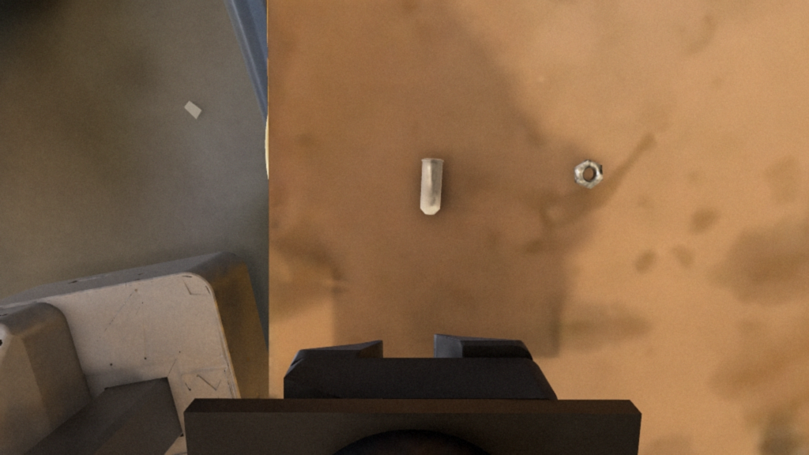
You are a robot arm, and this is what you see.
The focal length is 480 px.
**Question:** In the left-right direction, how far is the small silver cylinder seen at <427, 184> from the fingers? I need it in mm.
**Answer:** 8 millimetres to the right

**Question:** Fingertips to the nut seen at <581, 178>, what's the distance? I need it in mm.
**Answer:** 111 millimetres

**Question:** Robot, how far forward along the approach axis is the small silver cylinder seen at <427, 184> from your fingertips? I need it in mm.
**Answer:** 16 millimetres

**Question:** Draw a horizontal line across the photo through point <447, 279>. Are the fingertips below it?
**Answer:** yes

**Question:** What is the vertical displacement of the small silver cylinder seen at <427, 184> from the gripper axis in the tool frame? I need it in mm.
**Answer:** 73 millimetres up

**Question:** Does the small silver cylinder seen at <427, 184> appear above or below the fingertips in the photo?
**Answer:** above

